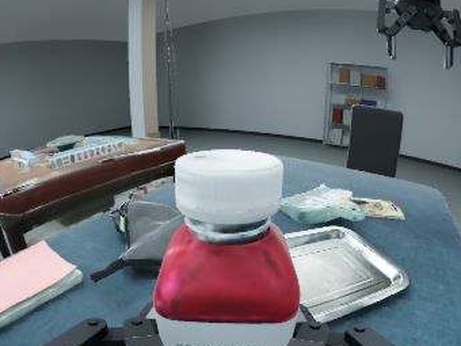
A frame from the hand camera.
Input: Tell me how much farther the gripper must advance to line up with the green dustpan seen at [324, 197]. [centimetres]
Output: Ignoring sideways offset, the green dustpan seen at [324, 197] is ahead of the fingertips along the tool axis by 39.3 centimetres.
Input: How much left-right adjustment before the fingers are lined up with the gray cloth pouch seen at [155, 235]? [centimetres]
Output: Taken left-right from the claw, the gray cloth pouch seen at [155, 235] is located 10.7 centimetres to the left.
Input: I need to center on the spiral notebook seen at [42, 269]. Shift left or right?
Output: To center on the spiral notebook seen at [42, 269], the arm must translate left.
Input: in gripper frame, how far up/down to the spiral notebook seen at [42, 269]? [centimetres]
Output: The up/down offset of the spiral notebook seen at [42, 269] from the tool axis, in the tool frame, is 4.0 centimetres down.
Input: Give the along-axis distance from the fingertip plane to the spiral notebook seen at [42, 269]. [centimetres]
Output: The forward distance from the fingertips along the tool axis to the spiral notebook seen at [42, 269] is 18.2 centimetres.
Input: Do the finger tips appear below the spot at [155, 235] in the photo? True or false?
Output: True.
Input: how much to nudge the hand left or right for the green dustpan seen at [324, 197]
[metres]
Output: The left/right gap between the gripper fingers and the green dustpan seen at [324, 197] measures 0.191 metres to the right.
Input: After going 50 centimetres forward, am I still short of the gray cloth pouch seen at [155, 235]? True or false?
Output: false
